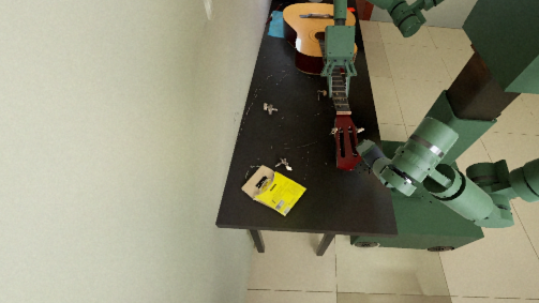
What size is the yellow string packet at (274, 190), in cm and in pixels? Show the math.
Real size ≈ 15.4 cm
Opposite edges: (250, 177), (295, 202)
Size in pixels = √((295 - 250)² + (202 - 177)²) = 51 px
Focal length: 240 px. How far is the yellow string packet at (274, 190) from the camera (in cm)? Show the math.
Depth = focal length · real size / size in pixels = 240 · 15.4 / 51 = 72.5 cm
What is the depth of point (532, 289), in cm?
128.9
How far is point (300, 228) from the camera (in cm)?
65.1
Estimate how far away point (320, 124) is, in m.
0.869
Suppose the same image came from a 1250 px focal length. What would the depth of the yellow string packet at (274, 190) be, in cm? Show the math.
Depth = focal length · real size / size in pixels = 1250 · 15.4 / 51 = 377.5 cm
